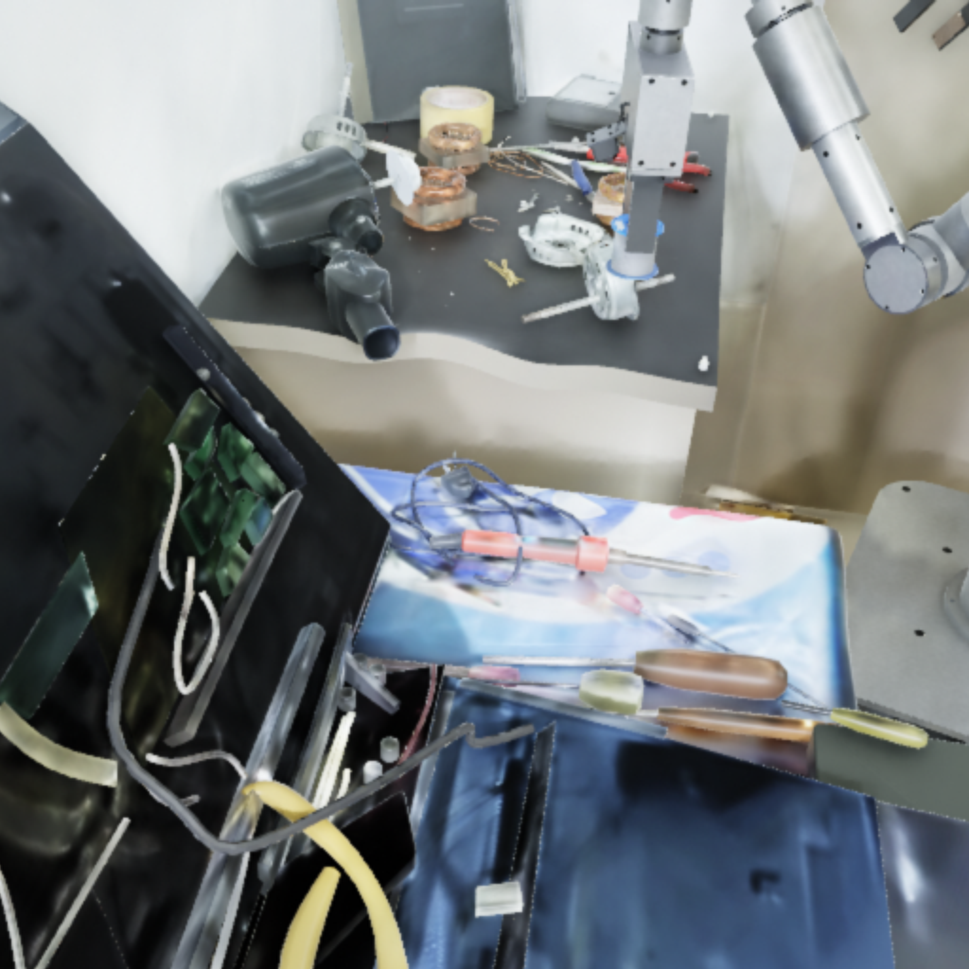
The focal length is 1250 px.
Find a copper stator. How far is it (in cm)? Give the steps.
Pixel: (447, 203)
Edges: (392, 198), (476, 198)
Apparent size = 476 - 392 = 84 px
Real size ≈ 9.9 cm
Distance = focal length · real size / apparent size = 1250 · 9.9 / 84 = 147.3 cm
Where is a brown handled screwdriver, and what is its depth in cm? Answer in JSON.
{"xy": [727, 669], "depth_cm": 90.6}
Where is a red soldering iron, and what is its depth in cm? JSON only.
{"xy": [585, 559], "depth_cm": 100.6}
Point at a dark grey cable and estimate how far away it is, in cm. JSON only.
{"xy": [241, 845], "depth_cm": 66.6}
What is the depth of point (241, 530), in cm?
80.7
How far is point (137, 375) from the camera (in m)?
0.81
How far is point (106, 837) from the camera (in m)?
0.64
